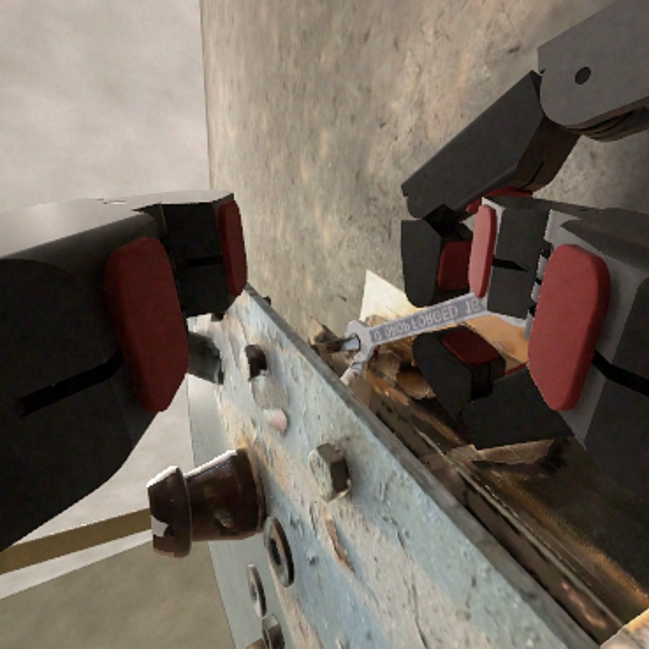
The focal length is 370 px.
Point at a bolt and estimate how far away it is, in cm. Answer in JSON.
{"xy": [322, 468], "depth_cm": 11.5}
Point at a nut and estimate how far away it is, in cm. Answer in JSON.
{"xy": [273, 623], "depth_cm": 20.3}
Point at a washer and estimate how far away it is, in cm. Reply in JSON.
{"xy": [285, 577], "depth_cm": 17.3}
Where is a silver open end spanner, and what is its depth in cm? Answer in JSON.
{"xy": [368, 343], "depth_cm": 28.4}
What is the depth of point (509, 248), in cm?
12.8
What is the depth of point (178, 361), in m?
0.087
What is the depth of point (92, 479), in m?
0.064
